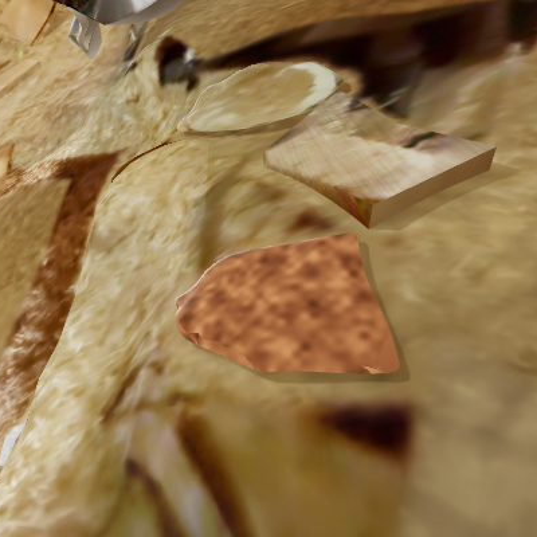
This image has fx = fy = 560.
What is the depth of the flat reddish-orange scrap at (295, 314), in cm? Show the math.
Physical span ≈ 14.6 cm
Endpoints: (182, 335), (377, 300)
Span in pixels = sqrt((377 - 182)^2 + (335 - 300)^2) = 198 px
Depth = focal length * physical span / span in pixels = 560 * 14.6 / 198 = 41.3 cm
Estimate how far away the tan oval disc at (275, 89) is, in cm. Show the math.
Physical span ≈ 22.9 cm
Endpoints: (186, 115), (335, 72)
Span in pixels = sqrt((335 - 186)^2 + (115 - 72)^2) = 155 px
Depth = focal length * physical span / span in pixels = 560 * 22.9 / 155 = 82.7 cm
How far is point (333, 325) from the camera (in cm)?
39.5
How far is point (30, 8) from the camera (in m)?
1.795
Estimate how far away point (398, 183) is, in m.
0.467
